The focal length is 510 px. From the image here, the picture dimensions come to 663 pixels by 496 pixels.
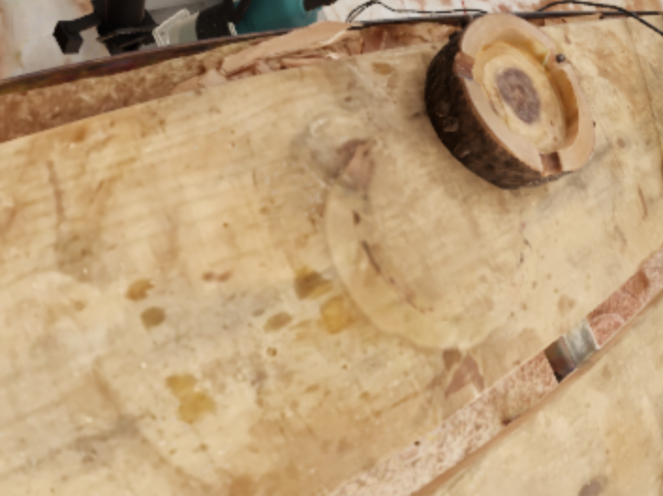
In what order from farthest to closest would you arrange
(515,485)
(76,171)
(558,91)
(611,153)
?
(611,153) > (558,91) > (515,485) > (76,171)

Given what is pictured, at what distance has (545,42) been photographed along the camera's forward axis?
39.4 cm

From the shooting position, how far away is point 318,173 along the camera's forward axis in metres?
0.35

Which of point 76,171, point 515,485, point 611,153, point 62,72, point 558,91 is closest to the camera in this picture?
point 76,171

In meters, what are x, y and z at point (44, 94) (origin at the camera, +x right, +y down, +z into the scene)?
(-0.218, -0.100, 0.326)

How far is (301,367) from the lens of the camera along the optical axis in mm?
319

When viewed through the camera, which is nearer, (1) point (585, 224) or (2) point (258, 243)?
(2) point (258, 243)

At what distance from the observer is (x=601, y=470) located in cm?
38.1

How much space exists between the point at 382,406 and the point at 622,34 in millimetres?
552

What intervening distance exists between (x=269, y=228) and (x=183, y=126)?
8.8 centimetres

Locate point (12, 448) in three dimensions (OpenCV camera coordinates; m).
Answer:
(-0.191, 0.122, 0.247)

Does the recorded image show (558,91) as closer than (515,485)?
No

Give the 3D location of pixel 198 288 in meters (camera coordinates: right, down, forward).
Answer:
(-0.082, 0.026, 0.307)

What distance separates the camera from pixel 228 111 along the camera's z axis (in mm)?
335

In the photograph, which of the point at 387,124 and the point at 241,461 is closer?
the point at 241,461

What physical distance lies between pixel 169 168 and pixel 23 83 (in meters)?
0.14

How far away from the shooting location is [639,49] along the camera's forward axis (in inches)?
21.50

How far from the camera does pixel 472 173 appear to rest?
0.40m

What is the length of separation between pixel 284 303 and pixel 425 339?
103 mm

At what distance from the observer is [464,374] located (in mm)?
357

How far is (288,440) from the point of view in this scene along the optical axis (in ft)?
1.00

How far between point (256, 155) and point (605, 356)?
34.6 cm

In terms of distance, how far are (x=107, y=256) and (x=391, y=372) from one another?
0.20m
